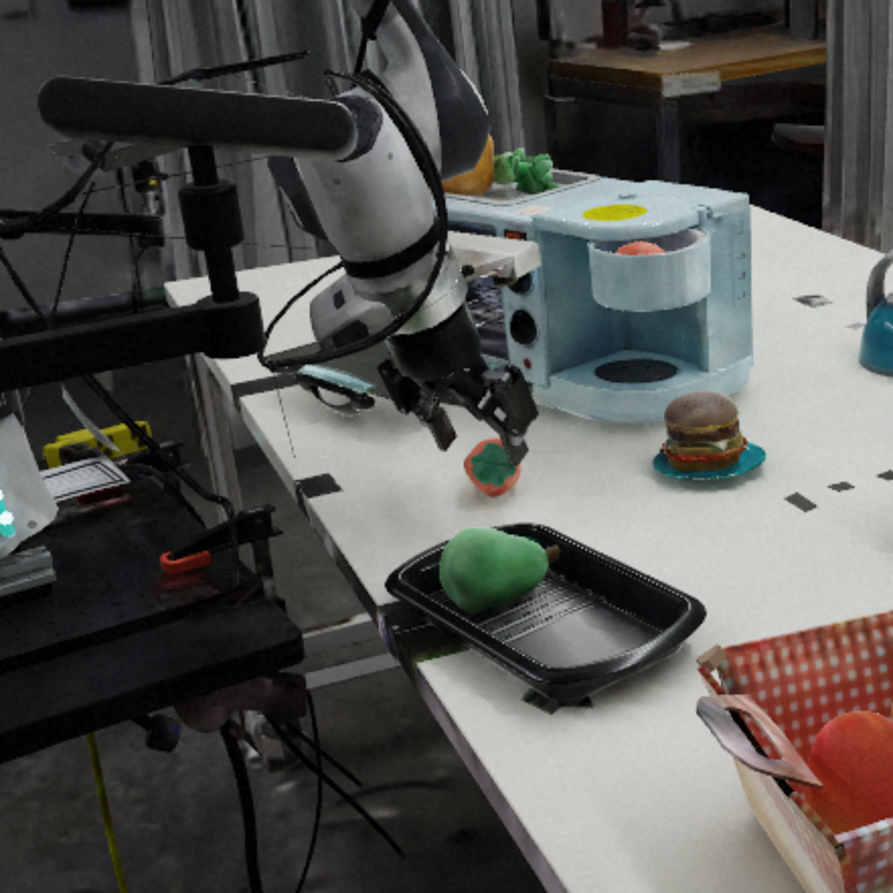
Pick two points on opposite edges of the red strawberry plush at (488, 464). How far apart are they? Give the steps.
Physical span ≈ 4.8 cm
Edges: (475, 447), (509, 490)
Span in pixels = sqrt((509 - 475)^2 + (490 - 447)^2) = 55 px
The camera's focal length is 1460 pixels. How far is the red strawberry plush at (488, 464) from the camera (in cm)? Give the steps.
Depth = focal length * physical span / span in pixels = 1460 * 4.8 / 55 = 127.4 cm
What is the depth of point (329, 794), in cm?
222.9
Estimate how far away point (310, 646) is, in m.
2.26
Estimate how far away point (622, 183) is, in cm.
156.5
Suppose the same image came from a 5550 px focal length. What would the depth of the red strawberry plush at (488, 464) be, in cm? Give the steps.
Depth = focal length * physical span / span in pixels = 5550 * 4.8 / 55 = 484.4 cm
